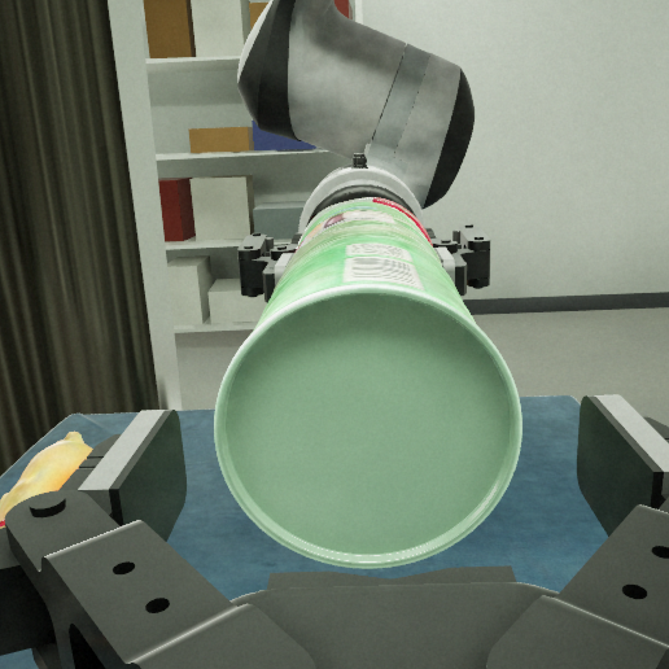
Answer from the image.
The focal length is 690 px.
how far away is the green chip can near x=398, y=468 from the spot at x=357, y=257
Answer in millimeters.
About 58 mm.
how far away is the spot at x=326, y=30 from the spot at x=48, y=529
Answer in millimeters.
About 465 mm.
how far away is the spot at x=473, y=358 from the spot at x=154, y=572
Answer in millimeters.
About 92 mm.
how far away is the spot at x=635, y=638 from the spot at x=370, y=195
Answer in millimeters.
About 377 mm.
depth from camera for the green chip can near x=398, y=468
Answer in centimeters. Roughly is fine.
About 16 cm.
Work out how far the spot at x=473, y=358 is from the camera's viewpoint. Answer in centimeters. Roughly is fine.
About 15 cm.
